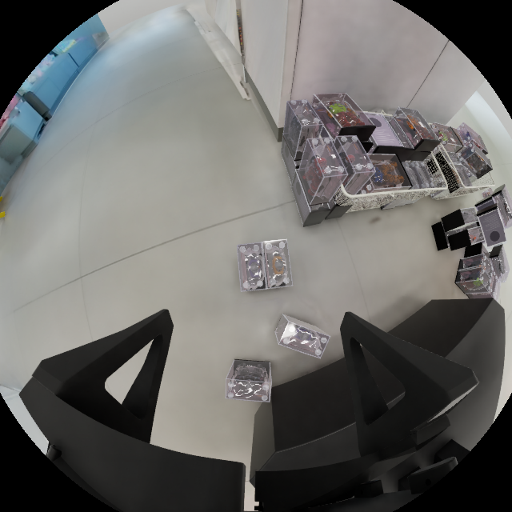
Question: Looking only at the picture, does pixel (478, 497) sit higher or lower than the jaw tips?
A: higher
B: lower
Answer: B

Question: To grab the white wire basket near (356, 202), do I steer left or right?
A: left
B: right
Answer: B

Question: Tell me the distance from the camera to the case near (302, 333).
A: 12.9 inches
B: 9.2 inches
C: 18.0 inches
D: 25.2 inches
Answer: A

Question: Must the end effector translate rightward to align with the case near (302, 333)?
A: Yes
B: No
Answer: A

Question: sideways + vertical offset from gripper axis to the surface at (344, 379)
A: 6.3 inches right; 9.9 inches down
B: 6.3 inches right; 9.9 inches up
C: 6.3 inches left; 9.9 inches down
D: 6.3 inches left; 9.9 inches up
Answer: A

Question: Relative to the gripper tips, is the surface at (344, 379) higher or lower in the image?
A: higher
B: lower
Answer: B

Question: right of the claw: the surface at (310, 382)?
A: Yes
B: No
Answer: A

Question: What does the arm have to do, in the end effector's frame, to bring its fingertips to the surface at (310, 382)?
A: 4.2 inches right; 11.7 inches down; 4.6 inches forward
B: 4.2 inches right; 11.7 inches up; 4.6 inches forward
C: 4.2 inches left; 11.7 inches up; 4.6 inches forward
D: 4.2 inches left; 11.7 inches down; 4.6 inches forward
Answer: A

